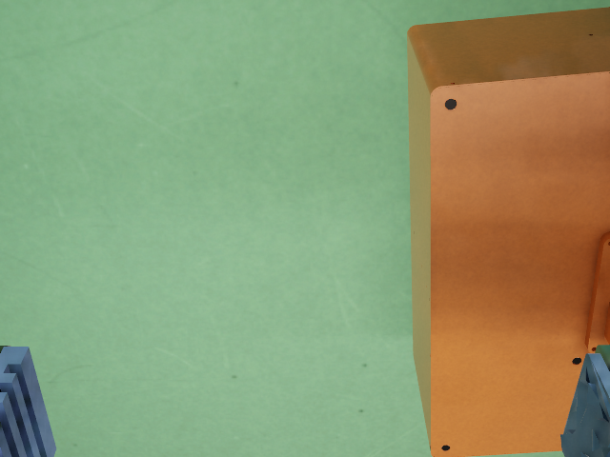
The spot at (604,100) or the spot at (28,351): which one is farther away from the camera?
the spot at (604,100)
What's the camera depth reading for the spot at (508,329)?
89.8 centimetres
Between the spot at (28,351) and the spot at (508,329), how far is it?
84.4 centimetres
Give me the range from the camera to the spot at (562,447).
12.4 centimetres
